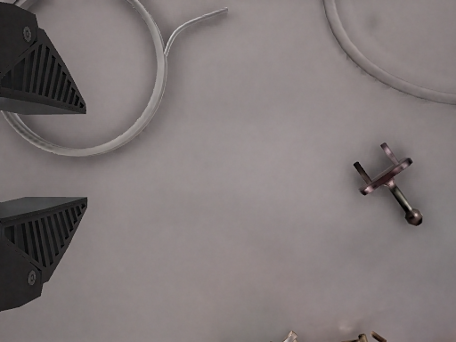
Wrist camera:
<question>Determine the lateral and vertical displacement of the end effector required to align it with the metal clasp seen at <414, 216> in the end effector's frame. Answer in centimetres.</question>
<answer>The in-plane displacement from the gripper axis to the metal clasp seen at <414, 216> amounts to 15.5 cm to the right and 2.8 cm down.</answer>
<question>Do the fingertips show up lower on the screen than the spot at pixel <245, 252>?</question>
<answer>No.</answer>
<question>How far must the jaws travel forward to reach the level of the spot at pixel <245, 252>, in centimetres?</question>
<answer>About 3.5 cm, forward only.</answer>
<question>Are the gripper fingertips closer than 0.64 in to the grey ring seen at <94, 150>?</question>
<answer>no</answer>
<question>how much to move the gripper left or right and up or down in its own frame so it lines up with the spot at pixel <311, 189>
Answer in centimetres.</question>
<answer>The sideways and vertical offset from the gripper's axis to the spot at pixel <311, 189> is 11.0 cm to the right and 1.6 cm down.</answer>
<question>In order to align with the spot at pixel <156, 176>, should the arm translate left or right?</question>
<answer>Right, no doubt.</answer>
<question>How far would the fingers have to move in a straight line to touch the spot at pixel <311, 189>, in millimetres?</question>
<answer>116 mm, roughly.</answer>
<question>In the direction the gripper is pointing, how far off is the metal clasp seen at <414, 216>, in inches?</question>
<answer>Roughly 1.1 in ahead of the tips.</answer>
